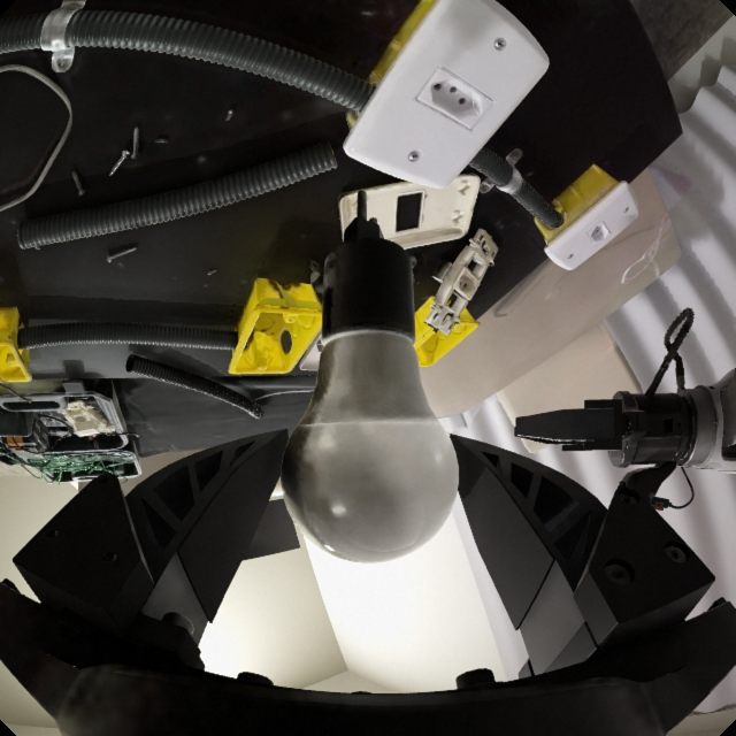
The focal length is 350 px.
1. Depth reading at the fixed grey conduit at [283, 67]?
12.7cm.
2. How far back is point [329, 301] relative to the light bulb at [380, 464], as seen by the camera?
3.0cm.
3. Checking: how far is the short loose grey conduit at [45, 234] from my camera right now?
14.8cm.
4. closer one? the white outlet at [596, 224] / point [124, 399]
The white outlet at [596, 224].
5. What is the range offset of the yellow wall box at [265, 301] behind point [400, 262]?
16.1cm.
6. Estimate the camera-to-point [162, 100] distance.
13.1cm.
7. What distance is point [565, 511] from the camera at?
7.2cm.
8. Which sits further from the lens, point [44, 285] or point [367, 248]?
Point [44, 285].
